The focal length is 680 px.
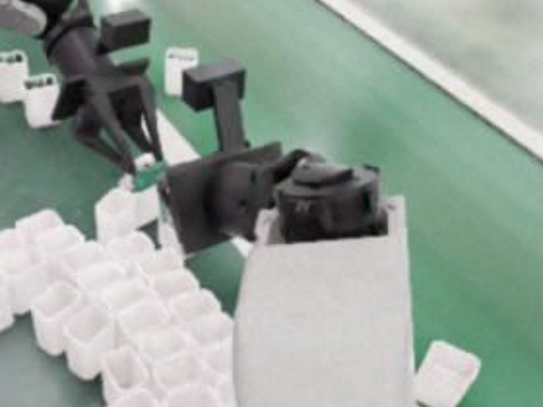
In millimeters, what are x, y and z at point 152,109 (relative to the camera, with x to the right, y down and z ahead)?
(-124, -95, 707)

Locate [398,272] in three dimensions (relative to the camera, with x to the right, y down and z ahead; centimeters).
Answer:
(6.5, 3.7, 36.8)

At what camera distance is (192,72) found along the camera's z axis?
512 mm

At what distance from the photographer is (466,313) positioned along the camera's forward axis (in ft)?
2.369

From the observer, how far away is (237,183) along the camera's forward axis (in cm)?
50.4

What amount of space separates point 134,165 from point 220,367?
22.6 centimetres

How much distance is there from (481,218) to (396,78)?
0.306 meters

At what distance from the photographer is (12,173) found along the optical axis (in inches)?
30.74

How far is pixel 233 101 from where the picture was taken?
0.519 meters

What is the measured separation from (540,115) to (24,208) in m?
0.718

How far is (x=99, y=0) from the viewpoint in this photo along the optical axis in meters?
1.147

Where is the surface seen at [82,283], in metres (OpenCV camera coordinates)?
(-0.177, 0.074, 0.612)

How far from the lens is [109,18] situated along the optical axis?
0.636m

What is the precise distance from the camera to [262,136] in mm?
913

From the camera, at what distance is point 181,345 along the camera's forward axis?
58.3cm

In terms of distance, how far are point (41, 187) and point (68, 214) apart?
58 millimetres
